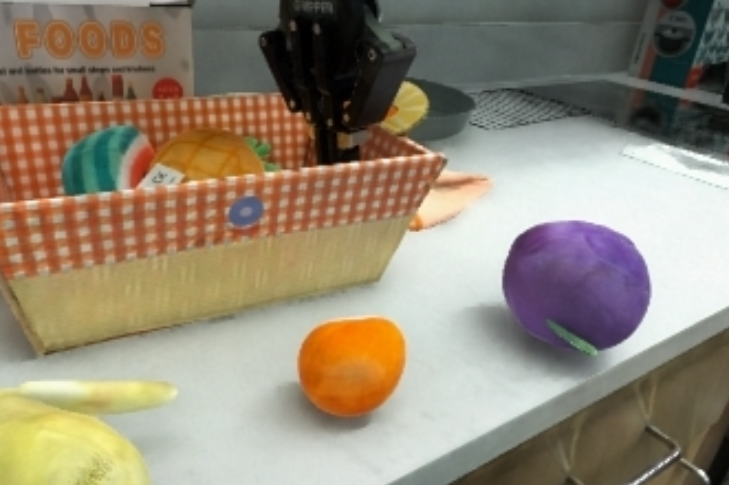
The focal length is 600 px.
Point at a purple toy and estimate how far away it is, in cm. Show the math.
Pixel: (586, 276)
Endpoints: (562, 347), (590, 223)
Span in the image = √((590 - 562)² + (347 - 223)²) = 127 px
True span ≈ 7.6 cm
Distance = focal length × true span / span in the image = 600 × 7.6 / 127 = 35.9 cm
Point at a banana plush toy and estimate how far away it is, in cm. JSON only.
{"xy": [7, 446], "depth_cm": 21.3}
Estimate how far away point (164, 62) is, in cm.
48.9
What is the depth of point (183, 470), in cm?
27.5
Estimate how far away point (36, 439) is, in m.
0.214
